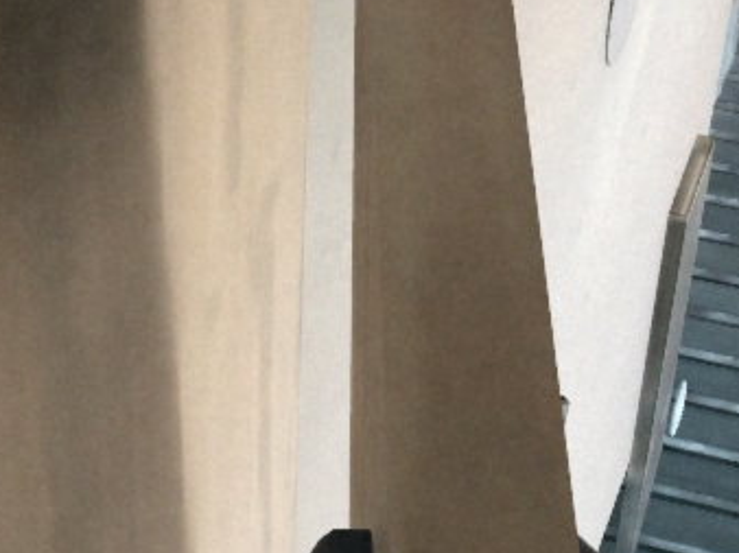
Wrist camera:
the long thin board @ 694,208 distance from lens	1595mm
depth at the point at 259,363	300mm
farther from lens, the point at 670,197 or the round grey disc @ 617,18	the point at 670,197
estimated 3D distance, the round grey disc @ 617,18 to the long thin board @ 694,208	610mm
